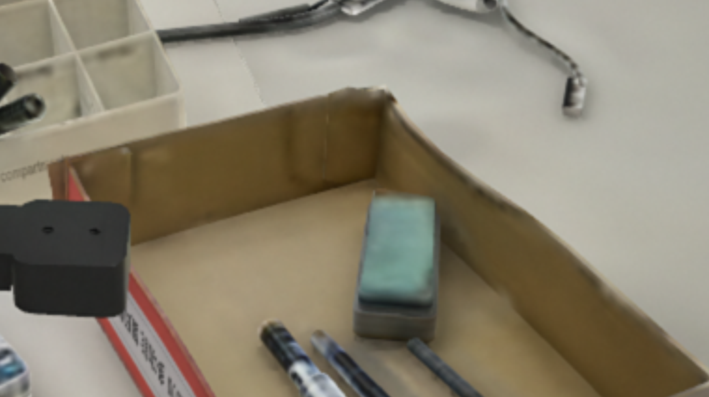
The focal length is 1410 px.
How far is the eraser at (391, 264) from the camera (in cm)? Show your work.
Real size ≈ 4.5 cm
Opposite edges: (360, 262), (438, 269)
Size in pixels = sqrt((438 - 360)^2 + (269 - 262)^2) = 78 px
Depth = focal length * real size / size in pixels = 1410 * 4.5 / 78 = 81.3 cm
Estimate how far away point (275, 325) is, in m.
0.81
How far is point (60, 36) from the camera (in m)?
0.98
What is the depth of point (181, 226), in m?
0.91
